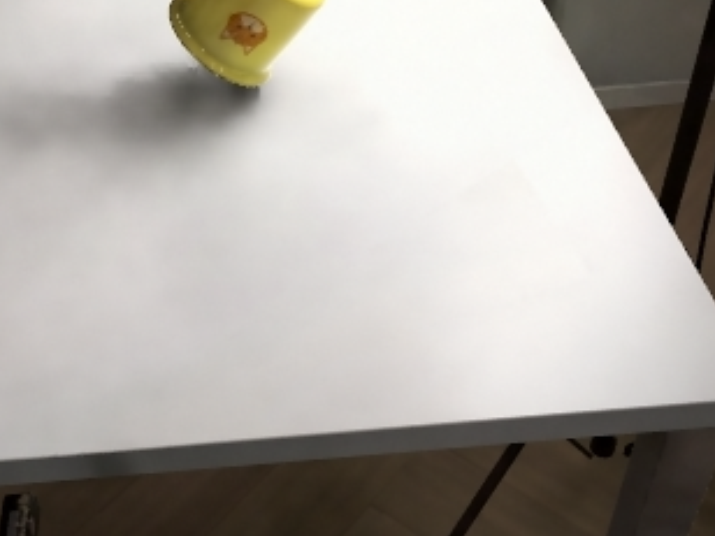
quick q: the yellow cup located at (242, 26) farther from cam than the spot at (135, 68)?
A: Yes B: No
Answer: B: No
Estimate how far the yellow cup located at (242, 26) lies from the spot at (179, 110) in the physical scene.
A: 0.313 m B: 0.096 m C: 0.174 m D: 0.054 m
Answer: B: 0.096 m
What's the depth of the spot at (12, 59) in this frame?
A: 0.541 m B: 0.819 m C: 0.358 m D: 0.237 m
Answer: B: 0.819 m
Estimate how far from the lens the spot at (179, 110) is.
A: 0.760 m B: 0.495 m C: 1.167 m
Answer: A: 0.760 m
